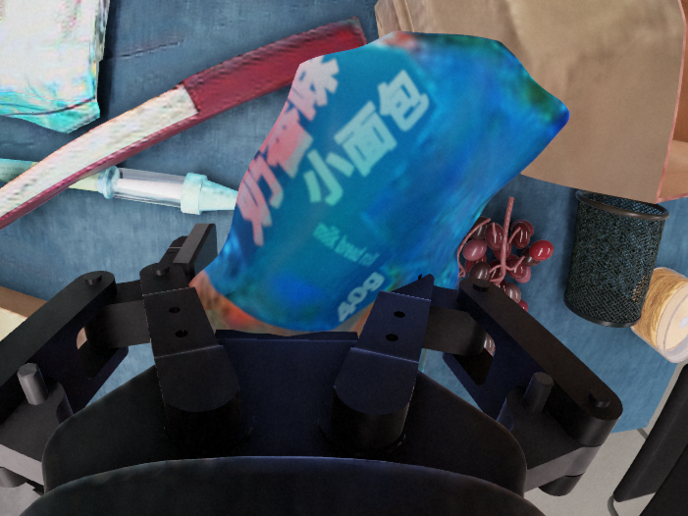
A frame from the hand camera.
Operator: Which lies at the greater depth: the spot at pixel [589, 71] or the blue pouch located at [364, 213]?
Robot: The spot at pixel [589, 71]
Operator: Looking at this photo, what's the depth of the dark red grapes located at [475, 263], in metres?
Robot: 0.346m
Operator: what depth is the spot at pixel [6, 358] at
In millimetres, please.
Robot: 67mm
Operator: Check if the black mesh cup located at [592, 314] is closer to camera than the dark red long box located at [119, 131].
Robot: No
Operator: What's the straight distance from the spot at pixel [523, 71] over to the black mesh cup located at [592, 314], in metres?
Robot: 0.307m
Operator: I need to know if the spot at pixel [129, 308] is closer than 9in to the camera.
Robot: Yes
